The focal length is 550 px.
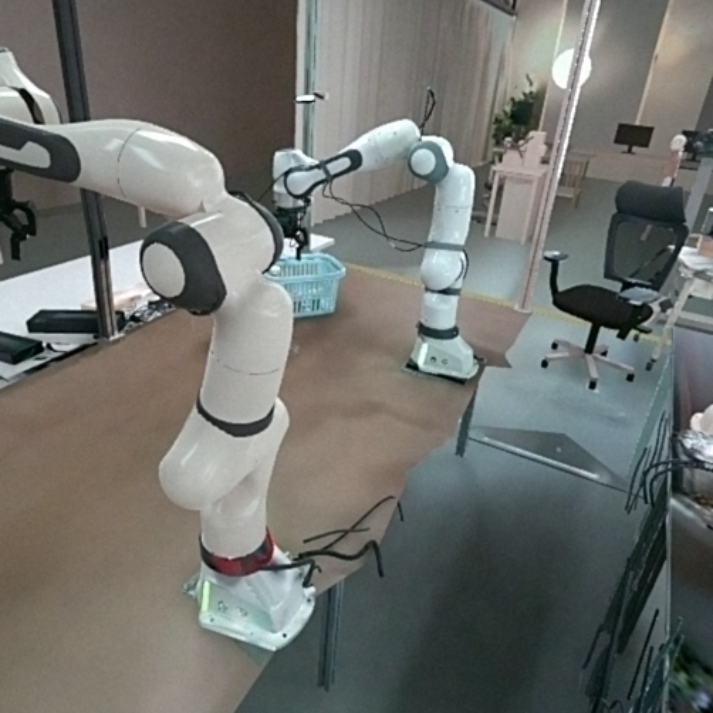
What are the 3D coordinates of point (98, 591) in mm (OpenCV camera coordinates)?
(-478, 434, 1039)

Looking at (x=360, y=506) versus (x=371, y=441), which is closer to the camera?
(x=360, y=506)

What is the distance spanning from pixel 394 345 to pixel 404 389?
0.959ft

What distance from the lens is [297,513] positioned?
4.083 feet

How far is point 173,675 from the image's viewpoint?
3.007 feet

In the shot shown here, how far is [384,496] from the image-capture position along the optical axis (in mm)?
1311

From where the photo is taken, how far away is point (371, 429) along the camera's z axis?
1536 millimetres

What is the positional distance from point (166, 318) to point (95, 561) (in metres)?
1.11

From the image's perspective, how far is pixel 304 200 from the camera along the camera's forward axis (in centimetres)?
181.0

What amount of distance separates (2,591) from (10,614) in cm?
5.9

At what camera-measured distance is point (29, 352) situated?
1.74 m

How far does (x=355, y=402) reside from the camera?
5.404 ft

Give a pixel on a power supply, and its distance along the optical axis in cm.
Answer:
(41,320), 188.6 cm

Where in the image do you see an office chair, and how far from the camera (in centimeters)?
(627, 297), 291.6 centimeters

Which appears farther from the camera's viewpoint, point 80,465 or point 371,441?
point 371,441

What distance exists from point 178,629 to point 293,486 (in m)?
0.41

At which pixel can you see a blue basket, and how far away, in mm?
(323, 279), 2054 mm

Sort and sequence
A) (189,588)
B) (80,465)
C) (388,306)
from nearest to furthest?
(189,588), (80,465), (388,306)

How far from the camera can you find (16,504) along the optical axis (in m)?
1.21

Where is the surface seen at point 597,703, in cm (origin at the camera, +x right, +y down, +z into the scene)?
(48.8, 70.1, 115.4)
